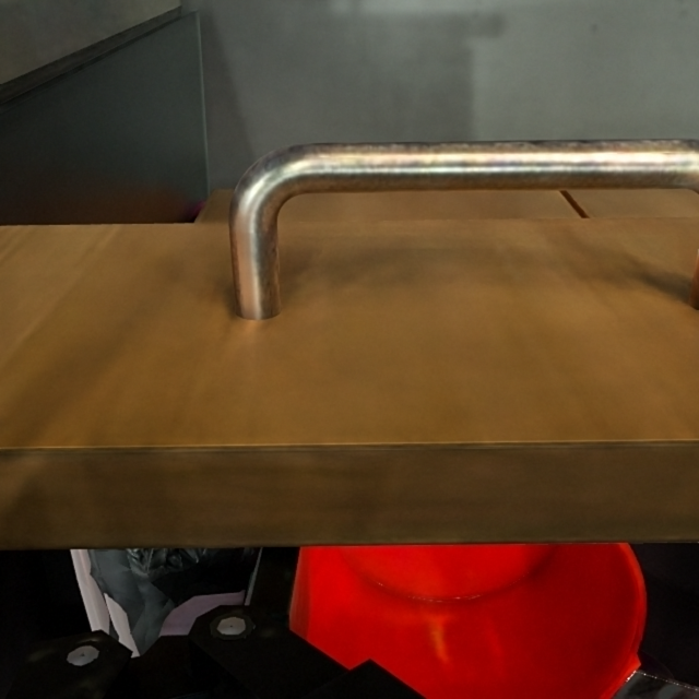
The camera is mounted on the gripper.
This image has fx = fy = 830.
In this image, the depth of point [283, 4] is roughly 845 millimetres.
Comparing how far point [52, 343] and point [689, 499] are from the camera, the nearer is point [689, 499].
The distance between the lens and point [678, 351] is 153 millimetres.
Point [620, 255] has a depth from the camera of 201 millimetres.
